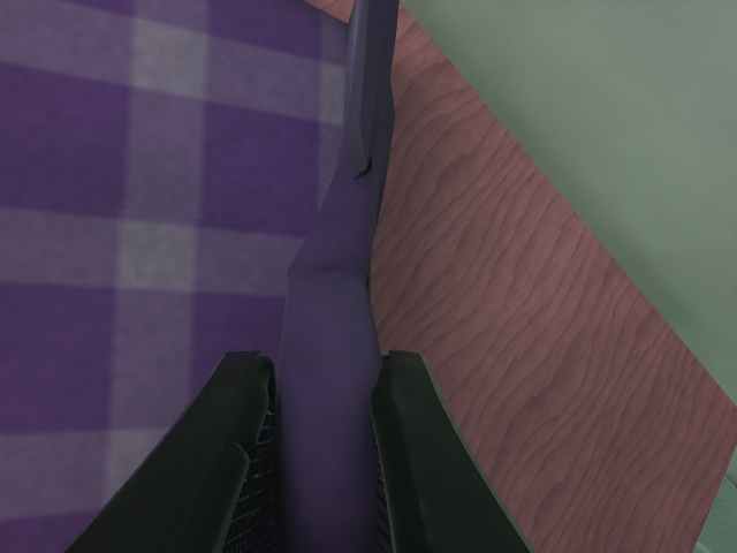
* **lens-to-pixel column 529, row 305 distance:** 7.2 inches
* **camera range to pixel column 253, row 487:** 2.7 inches
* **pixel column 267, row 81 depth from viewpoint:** 5.7 inches
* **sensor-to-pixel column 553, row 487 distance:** 7.1 inches
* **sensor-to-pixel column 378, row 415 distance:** 2.7 inches
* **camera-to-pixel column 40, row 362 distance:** 4.7 inches
